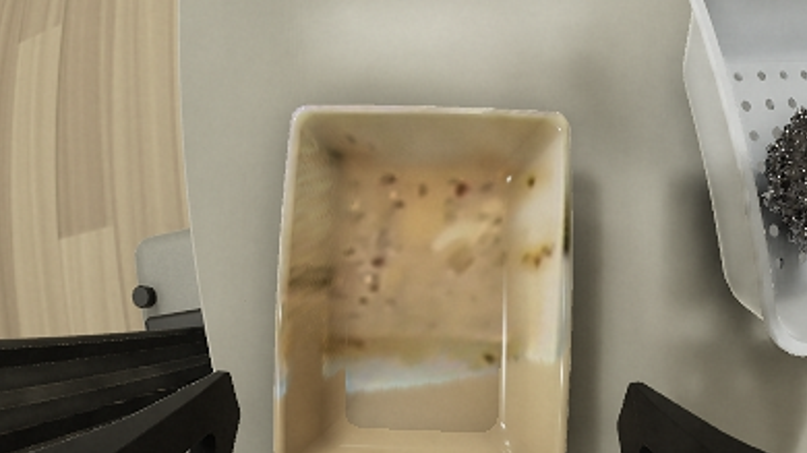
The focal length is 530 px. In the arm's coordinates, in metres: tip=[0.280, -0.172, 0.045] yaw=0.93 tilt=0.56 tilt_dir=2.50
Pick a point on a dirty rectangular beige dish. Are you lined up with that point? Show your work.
Dirty rectangular beige dish: at (466, 292)
Spot straight below the gripper: (430, 375)
Gap right in the image ≈ 0.009 m
Gap up in the image ≈ 0.026 m
Image right, in the arm's axes = (cos(yaw), sin(yaw)) = (cos(0.93), sin(0.93)) = (0.598, 0.802)
Image up, in the arm's axes = (-sin(yaw), cos(yaw)) = (-0.802, 0.598)
Move = gap right · image right + gap up · image up = 0.009 · (0.598, 0.802) + 0.026 · (-0.802, 0.598) = (-0.015, 0.023) m
Goal = tip + move = (0.280, -0.172) + (-0.015, 0.023) = (0.265, -0.149) m
Length of the move = √((-0.015)² + 0.023²) = 0.027 m
Lined up (within 0.02 m)? 0.027 ≥ 0.02, so no
